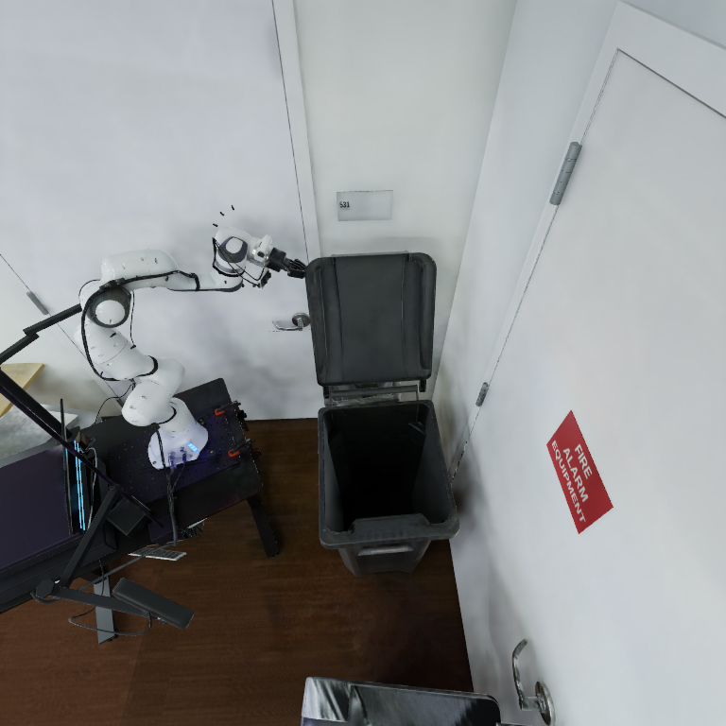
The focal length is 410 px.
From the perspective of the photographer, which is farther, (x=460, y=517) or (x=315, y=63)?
(x=460, y=517)

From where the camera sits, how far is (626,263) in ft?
2.21

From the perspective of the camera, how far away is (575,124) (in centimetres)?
80.6

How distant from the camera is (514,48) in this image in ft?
3.65

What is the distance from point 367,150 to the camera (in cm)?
136.8

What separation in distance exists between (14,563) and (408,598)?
157.2cm

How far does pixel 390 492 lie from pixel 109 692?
5.036 ft

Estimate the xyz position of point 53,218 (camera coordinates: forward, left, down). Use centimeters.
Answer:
(150.3, 114.5, -53.3)

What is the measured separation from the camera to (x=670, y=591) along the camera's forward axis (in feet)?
1.97

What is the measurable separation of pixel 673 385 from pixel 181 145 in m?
1.47

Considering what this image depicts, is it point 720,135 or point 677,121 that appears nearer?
point 720,135

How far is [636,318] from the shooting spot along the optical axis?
65.4 cm

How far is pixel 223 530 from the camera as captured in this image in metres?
2.19

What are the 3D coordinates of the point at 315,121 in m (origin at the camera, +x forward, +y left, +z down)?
(1.293, 0.152, -0.768)

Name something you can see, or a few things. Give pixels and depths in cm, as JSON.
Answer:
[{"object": "black bin", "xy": [409, 500], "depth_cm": 226.9}]

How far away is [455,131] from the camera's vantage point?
133.2cm

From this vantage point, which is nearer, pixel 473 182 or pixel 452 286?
pixel 473 182

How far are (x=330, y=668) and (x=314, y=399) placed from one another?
4.341 ft
